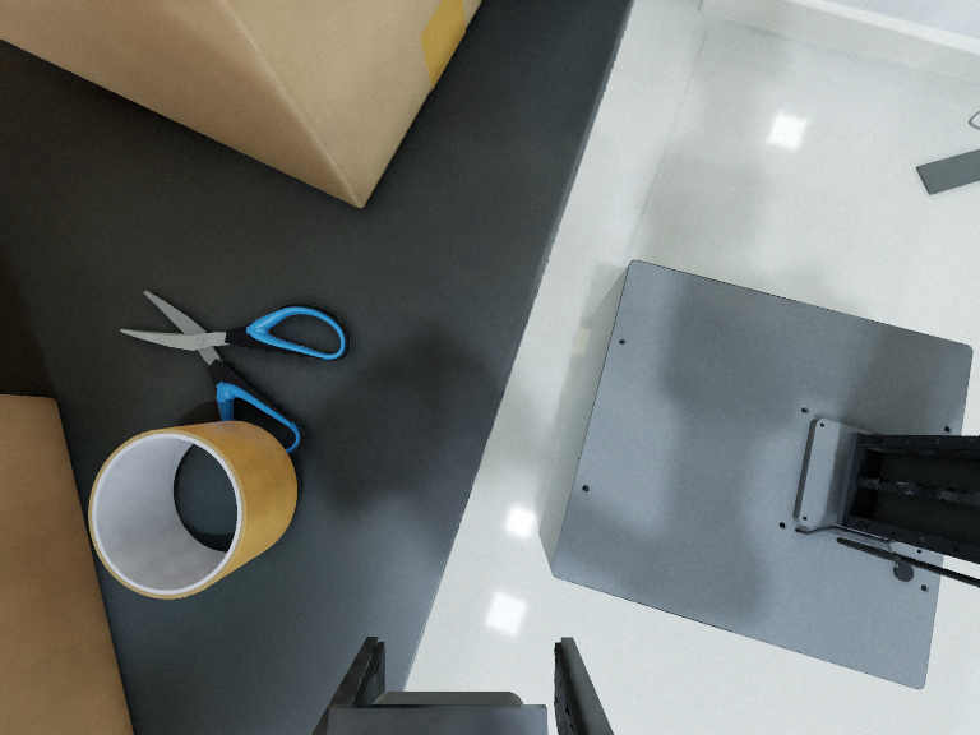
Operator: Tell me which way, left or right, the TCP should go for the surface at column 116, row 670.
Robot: Relative to the end effector, the surface at column 116, row 670 falls on the left.
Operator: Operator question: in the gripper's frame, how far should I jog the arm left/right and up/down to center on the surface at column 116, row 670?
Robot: The sideways and vertical offset from the gripper's axis to the surface at column 116, row 670 is 0.219 meters left and 0.082 meters down.
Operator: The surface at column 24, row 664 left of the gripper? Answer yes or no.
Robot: Yes.
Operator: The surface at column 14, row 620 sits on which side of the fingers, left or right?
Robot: To center on the surface at column 14, row 620, the arm must translate left.
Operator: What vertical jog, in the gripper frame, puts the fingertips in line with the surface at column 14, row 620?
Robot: In the end effector's frame, the vertical correction needed to align with the surface at column 14, row 620 is 0.030 meters down.
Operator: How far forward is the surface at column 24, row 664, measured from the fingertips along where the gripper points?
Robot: Along where the gripper points, the separation between its tips and the surface at column 24, row 664 is 0.085 meters.
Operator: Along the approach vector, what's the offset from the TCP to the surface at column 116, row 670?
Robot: In the pointing direction, the distance still to close between the jaws and the surface at column 116, row 670 is 0.128 meters.
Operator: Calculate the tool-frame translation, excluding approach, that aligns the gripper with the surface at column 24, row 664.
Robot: In the end effector's frame, pointing the fingers straight at the surface at column 24, row 664 calls for a shift of 0.230 meters left and 0.050 meters down.
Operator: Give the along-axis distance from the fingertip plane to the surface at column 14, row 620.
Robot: Measured along the approach axis, the fingertips are short of the surface at column 14, row 620 by 0.088 meters.
